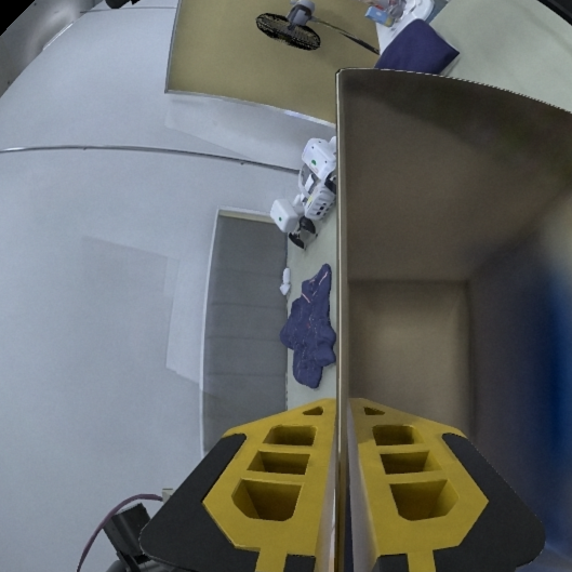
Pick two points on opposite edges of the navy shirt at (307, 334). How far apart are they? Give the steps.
Real span ≈ 38.5 cm
Endpoints: (303, 281), (311, 388)
Span in the image = √((311 - 303)² + (388 - 281)²) = 107 px
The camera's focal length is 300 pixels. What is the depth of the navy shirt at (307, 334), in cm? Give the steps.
Distance from the camera = focal length × real span / span in the image = 300 × 38.5 / 107 = 107.9 cm
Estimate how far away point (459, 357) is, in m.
0.284
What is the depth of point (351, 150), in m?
0.129
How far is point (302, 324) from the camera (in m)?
1.038
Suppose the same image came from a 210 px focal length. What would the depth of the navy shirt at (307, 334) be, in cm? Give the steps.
Distance from the camera = focal length × real span / span in the image = 210 × 38.5 / 107 = 75.6 cm
